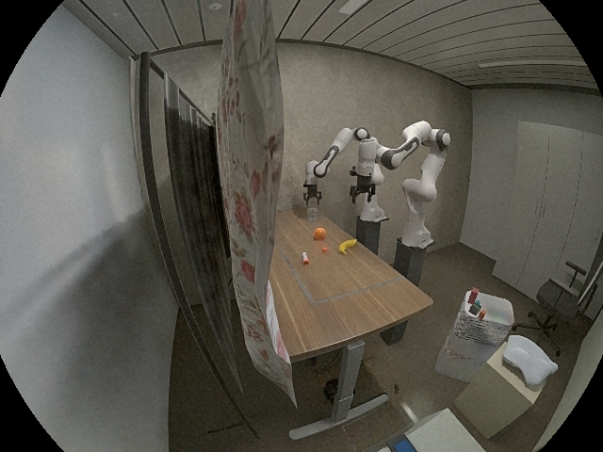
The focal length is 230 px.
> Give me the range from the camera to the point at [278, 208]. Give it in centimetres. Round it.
202cm.
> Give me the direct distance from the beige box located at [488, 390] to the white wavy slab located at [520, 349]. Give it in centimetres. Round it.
28cm.
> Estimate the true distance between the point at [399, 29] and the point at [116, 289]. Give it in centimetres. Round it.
262cm.
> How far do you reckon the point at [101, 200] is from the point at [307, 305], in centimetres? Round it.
129cm.
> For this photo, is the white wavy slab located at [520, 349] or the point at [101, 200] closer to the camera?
The white wavy slab located at [520, 349].
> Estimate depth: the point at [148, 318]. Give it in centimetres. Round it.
127cm.
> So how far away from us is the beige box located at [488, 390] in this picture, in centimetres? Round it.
69cm.
